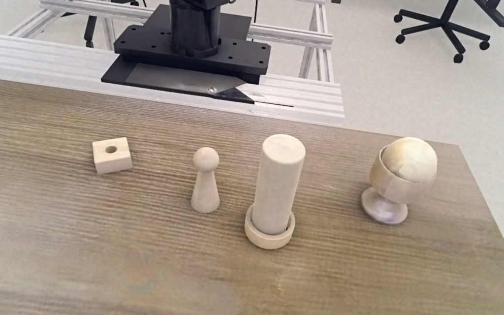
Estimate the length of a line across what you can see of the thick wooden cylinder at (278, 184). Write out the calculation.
Actual span ≈ 2.8 cm
Edge pixels: (257, 179), (296, 189)
Span in the image = √((296 − 257)² + (189 − 179)²) = 40 px
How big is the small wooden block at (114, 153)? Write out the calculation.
Actual span ≈ 3.0 cm
Edge pixels: (94, 158), (129, 151)
Span in the image = √((129 − 94)² + (158 − 151)²) = 36 px
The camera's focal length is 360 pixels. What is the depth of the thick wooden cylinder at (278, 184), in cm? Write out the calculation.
Depth = focal length × actual span ÷ span in the image = 360 × 2.8 ÷ 40 = 25.2 cm
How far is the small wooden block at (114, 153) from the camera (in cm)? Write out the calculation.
Depth = focal length × actual span ÷ span in the image = 360 × 3.0 ÷ 36 = 30.0 cm
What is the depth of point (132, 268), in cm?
25.9
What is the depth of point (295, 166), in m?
0.228
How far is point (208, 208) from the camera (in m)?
0.300
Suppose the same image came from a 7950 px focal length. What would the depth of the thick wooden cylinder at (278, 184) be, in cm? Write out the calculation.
Depth = focal length × actual span ÷ span in the image = 7950 × 2.8 ÷ 40 = 556.5 cm
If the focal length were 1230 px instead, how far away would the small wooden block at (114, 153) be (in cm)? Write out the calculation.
Depth = focal length × actual span ÷ span in the image = 1230 × 3.0 ÷ 36 = 102.5 cm
